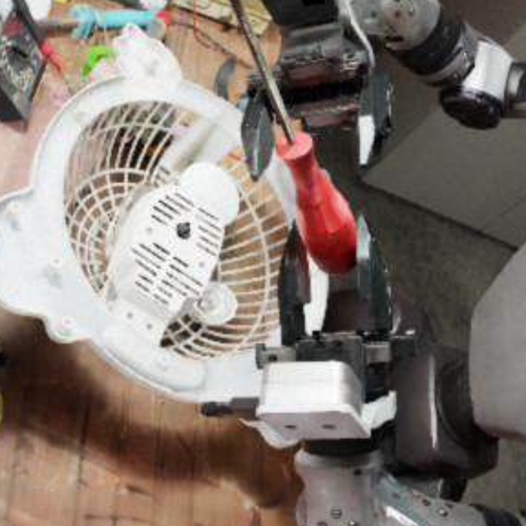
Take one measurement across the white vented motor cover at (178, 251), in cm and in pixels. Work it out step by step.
Real size ≈ 7.7 cm
Opposite edges: (124, 224), (213, 268)
Size in pixels = √((213 - 124)² + (268 - 224)²) = 99 px
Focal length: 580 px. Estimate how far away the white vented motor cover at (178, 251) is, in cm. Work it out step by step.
Depth = focal length · real size / size in pixels = 580 · 7.7 / 99 = 45.1 cm
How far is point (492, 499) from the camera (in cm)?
145.5
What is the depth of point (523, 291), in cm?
42.7
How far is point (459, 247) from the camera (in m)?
1.97
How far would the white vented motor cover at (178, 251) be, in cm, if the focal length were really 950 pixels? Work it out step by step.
Depth = focal length · real size / size in pixels = 950 · 7.7 / 99 = 73.9 cm
